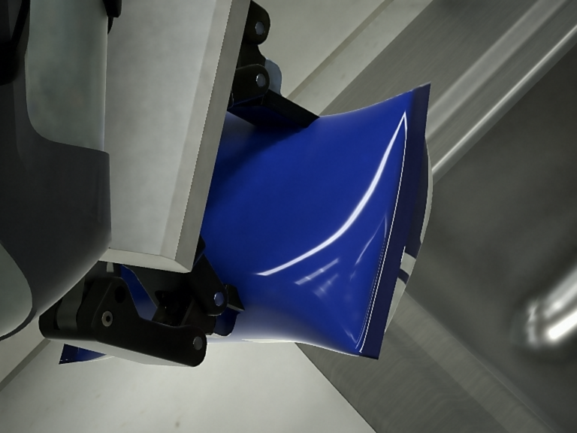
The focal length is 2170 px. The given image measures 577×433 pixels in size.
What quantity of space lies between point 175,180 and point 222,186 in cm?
17.7

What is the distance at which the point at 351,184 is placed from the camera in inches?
31.00

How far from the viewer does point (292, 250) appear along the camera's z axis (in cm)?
77.5

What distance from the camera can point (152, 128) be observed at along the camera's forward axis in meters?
0.629

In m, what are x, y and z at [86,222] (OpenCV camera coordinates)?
(-0.048, 0.001, 0.513)

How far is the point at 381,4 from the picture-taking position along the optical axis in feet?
3.846

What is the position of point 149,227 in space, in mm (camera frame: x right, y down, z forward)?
(-40, 3, 621)

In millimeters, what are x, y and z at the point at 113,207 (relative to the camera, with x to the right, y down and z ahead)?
(-51, -2, 626)

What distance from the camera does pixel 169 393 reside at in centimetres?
107.3

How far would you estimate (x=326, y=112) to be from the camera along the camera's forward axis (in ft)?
3.728

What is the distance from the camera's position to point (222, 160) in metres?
0.808

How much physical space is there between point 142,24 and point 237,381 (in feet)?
1.406

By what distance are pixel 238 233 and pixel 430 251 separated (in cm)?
29.6

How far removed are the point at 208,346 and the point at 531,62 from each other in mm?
213

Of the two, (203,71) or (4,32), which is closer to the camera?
(4,32)

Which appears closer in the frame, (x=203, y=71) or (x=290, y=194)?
(x=203, y=71)

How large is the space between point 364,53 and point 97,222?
65.4cm

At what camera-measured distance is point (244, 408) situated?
102.8cm

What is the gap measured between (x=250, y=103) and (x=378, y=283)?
0.269ft

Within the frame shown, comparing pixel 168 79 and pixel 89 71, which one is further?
pixel 168 79

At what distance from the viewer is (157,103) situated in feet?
2.070

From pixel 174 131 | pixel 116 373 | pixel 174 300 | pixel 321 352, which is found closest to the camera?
pixel 174 131

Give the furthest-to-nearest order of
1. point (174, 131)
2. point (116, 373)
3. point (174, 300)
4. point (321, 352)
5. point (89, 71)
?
1. point (116, 373)
2. point (321, 352)
3. point (174, 300)
4. point (174, 131)
5. point (89, 71)
